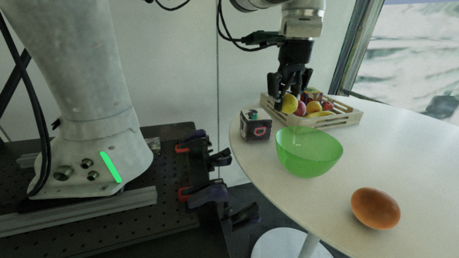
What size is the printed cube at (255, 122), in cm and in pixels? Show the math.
True size ≈ 10.7 cm
Edges: (255, 108), (255, 141)
Size in pixels = 141 − 108 = 33 px
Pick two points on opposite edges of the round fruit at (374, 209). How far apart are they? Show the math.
True size ≈ 6.9 cm
Edges: (366, 225), (384, 191)
Size in pixels = √((384 − 366)² + (225 − 191)²) = 38 px
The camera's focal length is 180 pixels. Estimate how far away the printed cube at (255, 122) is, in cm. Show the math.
Depth = focal length × true size ÷ size in pixels = 180 × 10.7 ÷ 33 = 58.4 cm
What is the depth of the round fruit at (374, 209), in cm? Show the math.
Depth = focal length × true size ÷ size in pixels = 180 × 6.9 ÷ 38 = 32.7 cm
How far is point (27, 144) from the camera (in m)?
0.56
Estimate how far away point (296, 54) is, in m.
0.39
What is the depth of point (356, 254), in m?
0.29
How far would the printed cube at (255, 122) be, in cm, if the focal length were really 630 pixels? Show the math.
Depth = focal length × true size ÷ size in pixels = 630 × 10.7 ÷ 33 = 204.3 cm
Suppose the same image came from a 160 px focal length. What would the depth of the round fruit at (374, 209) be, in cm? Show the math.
Depth = focal length × true size ÷ size in pixels = 160 × 6.9 ÷ 38 = 29.1 cm
